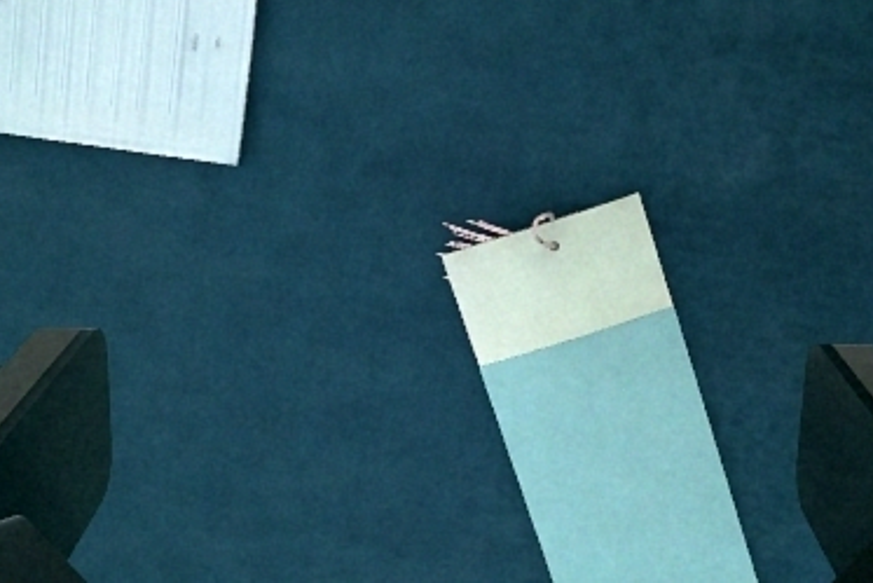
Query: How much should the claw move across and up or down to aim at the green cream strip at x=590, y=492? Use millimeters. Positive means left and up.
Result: [-44, -145]
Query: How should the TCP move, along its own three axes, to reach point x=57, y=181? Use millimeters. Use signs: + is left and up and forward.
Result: [133, -33, 242]
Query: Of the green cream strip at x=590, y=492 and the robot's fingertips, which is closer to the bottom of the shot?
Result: the green cream strip at x=590, y=492
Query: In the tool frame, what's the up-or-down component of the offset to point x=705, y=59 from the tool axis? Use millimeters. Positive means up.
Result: 6
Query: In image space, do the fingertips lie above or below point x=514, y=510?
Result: above
